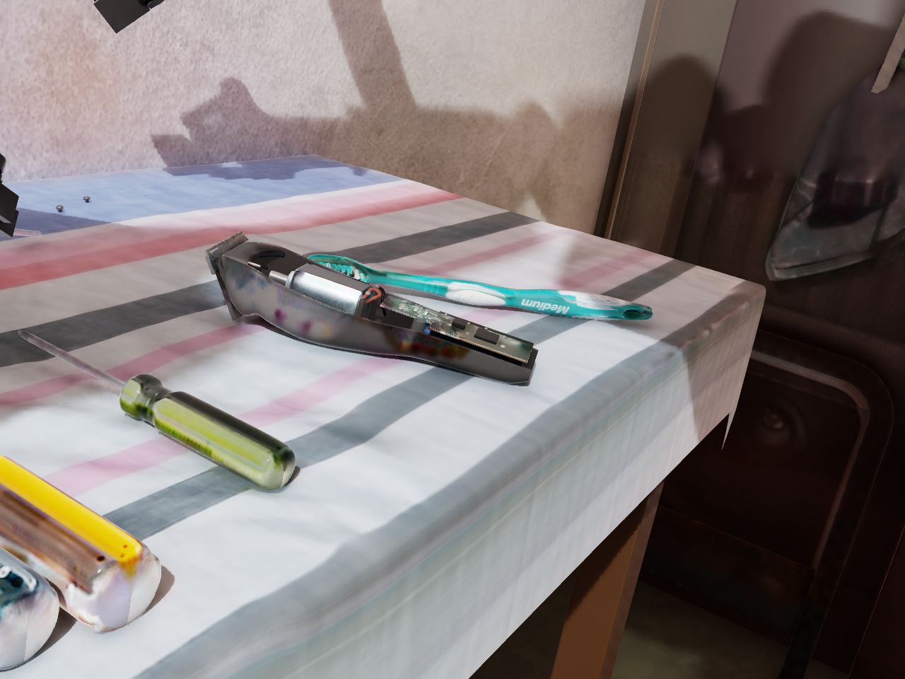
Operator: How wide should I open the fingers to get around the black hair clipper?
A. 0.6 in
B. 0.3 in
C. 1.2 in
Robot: C
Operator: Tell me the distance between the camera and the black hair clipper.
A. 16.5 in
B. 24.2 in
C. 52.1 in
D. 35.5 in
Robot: A
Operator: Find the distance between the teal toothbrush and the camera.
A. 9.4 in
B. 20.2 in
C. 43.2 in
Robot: B
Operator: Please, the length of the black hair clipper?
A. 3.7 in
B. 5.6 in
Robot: B
